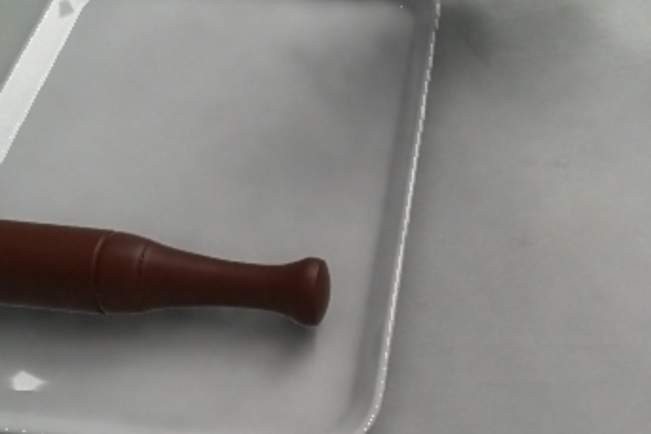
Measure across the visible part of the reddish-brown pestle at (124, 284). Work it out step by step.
Actual size ≈ 2.9 cm
Edges: (122, 314), (130, 233)
Size in pixels = √((130 - 122)² + (314 - 233)²) = 81 px
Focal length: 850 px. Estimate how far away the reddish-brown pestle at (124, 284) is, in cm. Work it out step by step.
Distance = focal length × actual size / size in pixels = 850 × 2.9 / 81 = 30.4 cm
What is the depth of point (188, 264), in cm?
29.7
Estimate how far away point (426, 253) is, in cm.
33.6
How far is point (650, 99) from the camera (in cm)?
38.3
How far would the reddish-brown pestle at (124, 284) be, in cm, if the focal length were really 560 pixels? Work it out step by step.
Distance = focal length × actual size / size in pixels = 560 × 2.9 / 81 = 20.0 cm
